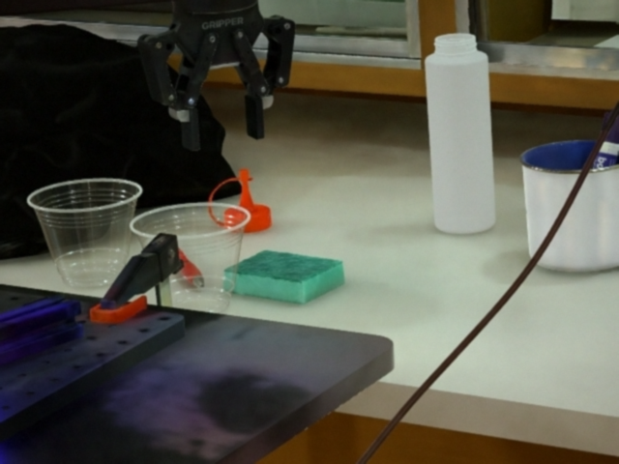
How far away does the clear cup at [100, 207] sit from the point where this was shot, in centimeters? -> 197 centimetres
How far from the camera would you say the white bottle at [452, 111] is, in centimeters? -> 204 centimetres
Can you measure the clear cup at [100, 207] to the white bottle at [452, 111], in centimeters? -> 31 centimetres
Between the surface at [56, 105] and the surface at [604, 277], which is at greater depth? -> The surface at [56, 105]
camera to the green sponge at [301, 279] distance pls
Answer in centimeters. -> 192 centimetres
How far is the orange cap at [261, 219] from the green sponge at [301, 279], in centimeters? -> 22 centimetres
